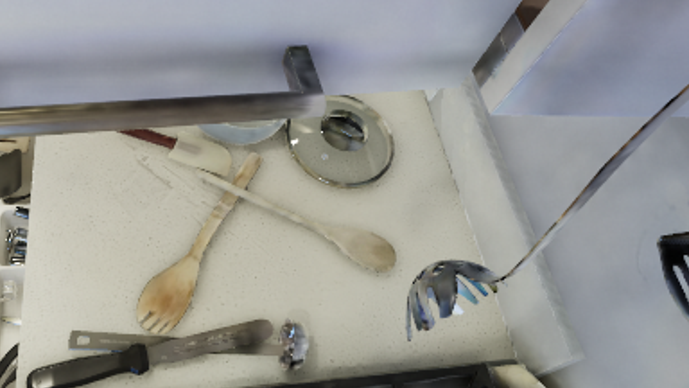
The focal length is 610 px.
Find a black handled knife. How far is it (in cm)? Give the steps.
Pixel: (79, 367)
Endpoints: (25, 382), (272, 331)
Size in pixels = √((272 − 25)² + (382 − 331)²) = 252 px
Real size ≈ 28.8 cm
Distance = focal length × real size ÷ size in pixels = 610 × 28.8 ÷ 252 = 69.7 cm
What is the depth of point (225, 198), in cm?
85.0
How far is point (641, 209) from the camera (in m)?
0.643
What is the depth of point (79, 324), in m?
0.729
